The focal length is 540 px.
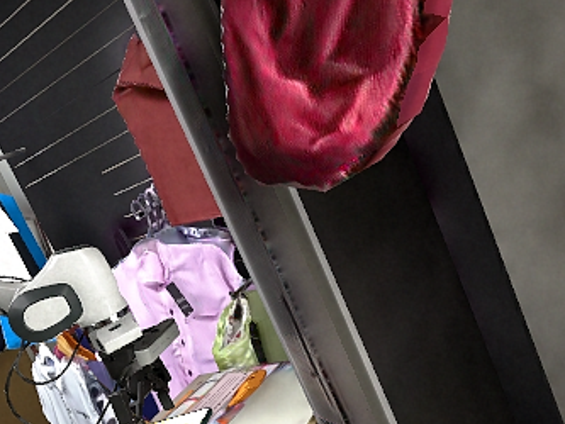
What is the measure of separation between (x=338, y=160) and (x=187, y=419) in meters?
0.600

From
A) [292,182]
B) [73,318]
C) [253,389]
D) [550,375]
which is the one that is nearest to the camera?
[292,182]

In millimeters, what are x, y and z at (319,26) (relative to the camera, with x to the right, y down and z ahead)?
(40, -202, 603)

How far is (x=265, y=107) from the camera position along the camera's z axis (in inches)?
26.17

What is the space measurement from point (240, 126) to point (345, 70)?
0.171 meters

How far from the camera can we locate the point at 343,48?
58.7 cm

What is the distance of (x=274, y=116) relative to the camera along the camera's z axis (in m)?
0.656

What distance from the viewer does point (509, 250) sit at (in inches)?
57.72

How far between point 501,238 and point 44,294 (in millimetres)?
1148

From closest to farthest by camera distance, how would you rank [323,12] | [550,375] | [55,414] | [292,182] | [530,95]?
[323,12], [292,182], [530,95], [550,375], [55,414]

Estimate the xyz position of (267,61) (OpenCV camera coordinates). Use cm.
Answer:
(-1.9, -18.0, 66.1)

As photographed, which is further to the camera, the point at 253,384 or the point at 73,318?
the point at 253,384

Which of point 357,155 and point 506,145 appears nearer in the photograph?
point 357,155

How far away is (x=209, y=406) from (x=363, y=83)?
701mm

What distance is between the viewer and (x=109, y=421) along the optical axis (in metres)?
1.449

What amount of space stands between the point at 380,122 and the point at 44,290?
603mm

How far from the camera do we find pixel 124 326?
88.2cm

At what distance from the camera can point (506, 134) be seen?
4.528 ft

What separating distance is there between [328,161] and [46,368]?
1300 millimetres

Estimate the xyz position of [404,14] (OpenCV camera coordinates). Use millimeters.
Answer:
(118, -192, 540)

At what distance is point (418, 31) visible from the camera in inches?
21.13

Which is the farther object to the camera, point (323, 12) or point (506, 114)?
point (506, 114)

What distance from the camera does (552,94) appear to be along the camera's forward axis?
1.305 meters
